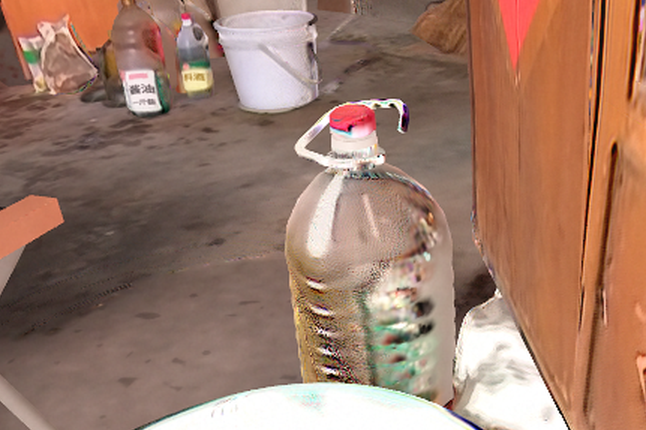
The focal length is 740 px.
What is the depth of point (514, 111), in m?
0.56
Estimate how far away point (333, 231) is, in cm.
69.0
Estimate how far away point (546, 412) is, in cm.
67.1
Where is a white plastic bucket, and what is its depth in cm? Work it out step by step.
Pixel: (288, 42)
Edge pixels: (228, 64), (316, 54)
Span in pixels = √((316 − 228)² + (64 − 54)²) = 89 px
True span ≈ 21.7 cm
Depth = focal length × true span / span in pixels = 740 × 21.7 / 89 = 180.4 cm
